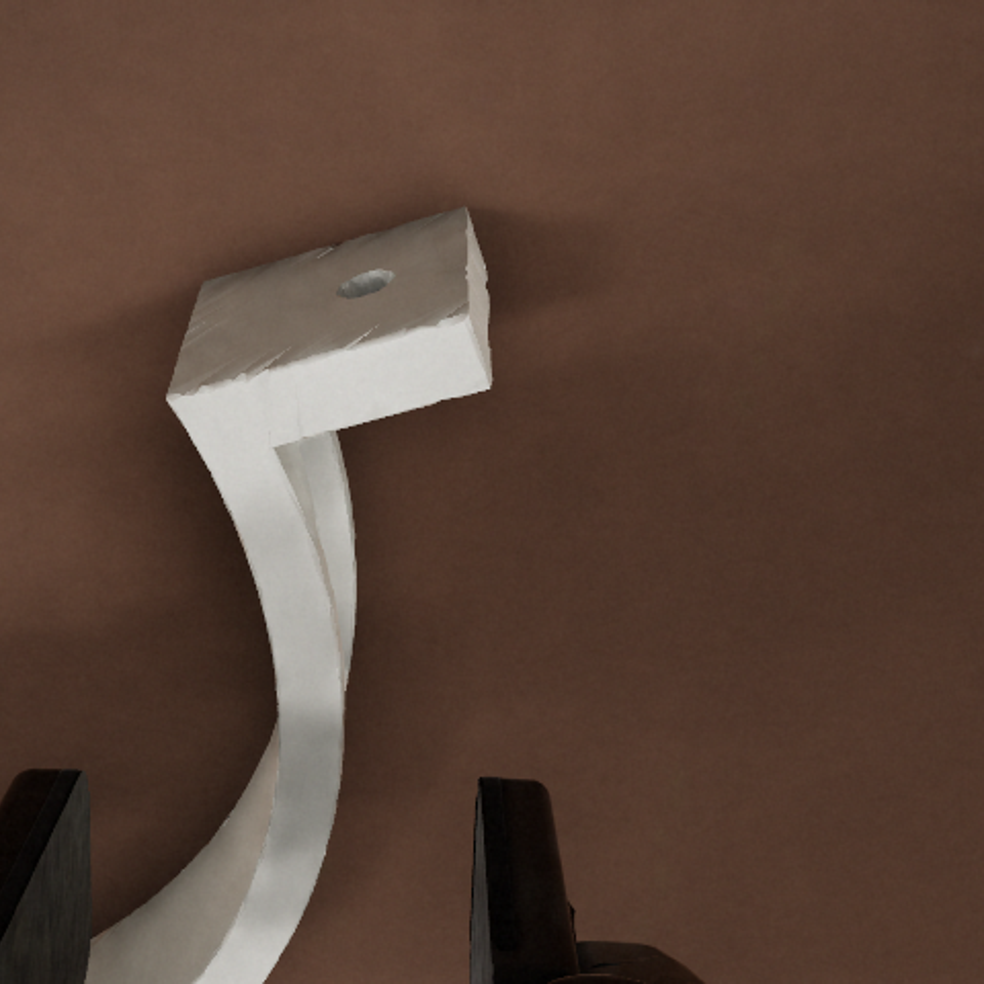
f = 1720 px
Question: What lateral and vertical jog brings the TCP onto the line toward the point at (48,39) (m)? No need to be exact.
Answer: Left: 0.02 m, then up: 0.08 m.

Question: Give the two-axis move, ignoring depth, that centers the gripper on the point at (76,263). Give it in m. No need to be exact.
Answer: Left: 0.02 m, then up: 0.06 m.

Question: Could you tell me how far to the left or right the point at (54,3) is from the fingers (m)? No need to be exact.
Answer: Left: 0.02 m.

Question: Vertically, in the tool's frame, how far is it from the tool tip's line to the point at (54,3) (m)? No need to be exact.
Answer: Up: 0.08 m.

